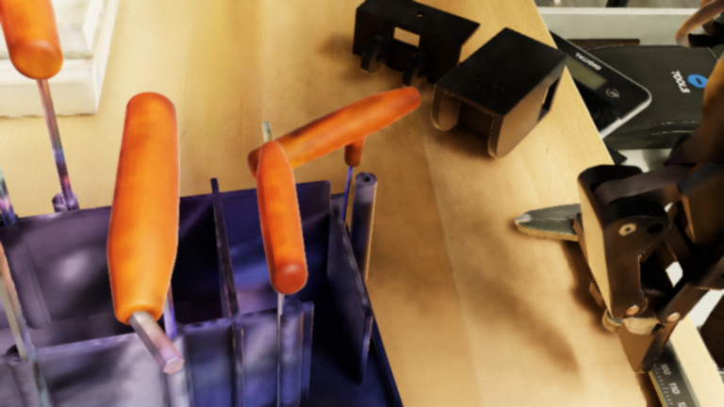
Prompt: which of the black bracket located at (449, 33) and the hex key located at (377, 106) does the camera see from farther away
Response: The black bracket

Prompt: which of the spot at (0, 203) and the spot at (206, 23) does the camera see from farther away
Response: The spot at (206, 23)

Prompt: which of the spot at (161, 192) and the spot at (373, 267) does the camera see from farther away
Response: The spot at (373, 267)

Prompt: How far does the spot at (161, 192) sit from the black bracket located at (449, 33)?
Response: 32.3 cm

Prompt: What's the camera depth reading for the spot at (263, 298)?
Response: 36.0 cm

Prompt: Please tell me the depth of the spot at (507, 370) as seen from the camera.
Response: 34.9 cm

